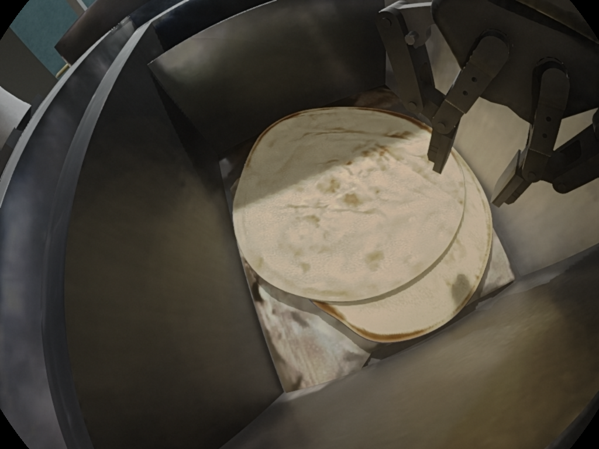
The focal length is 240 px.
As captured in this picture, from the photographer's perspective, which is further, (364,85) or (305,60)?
(364,85)

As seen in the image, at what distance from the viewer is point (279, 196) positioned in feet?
0.826

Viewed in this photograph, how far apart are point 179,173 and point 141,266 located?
0.112 m

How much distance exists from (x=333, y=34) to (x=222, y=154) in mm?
223

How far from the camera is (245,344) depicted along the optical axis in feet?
0.591

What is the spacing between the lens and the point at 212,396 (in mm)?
107

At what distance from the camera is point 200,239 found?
0.615 feet

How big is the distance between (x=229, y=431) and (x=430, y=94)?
0.221 metres

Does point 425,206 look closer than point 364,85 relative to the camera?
Yes

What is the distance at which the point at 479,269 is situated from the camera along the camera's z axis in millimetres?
183

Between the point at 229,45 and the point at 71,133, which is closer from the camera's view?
the point at 71,133

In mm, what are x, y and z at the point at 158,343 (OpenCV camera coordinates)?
(-68, 57, 93)

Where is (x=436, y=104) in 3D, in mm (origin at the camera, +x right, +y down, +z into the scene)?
(73, -64, 104)

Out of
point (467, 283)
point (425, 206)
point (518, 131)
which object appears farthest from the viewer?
point (425, 206)

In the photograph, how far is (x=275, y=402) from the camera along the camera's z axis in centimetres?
16.6

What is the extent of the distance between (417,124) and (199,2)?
1.111 ft

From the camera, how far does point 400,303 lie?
191 millimetres

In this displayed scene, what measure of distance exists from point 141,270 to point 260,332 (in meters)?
0.149

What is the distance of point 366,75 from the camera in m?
0.294

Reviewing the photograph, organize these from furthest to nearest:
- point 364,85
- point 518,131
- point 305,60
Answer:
point 364,85 > point 305,60 > point 518,131

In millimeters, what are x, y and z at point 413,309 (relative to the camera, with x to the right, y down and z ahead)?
(100, 74, 186)

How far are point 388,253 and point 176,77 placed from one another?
28.4 cm

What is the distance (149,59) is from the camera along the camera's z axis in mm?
187
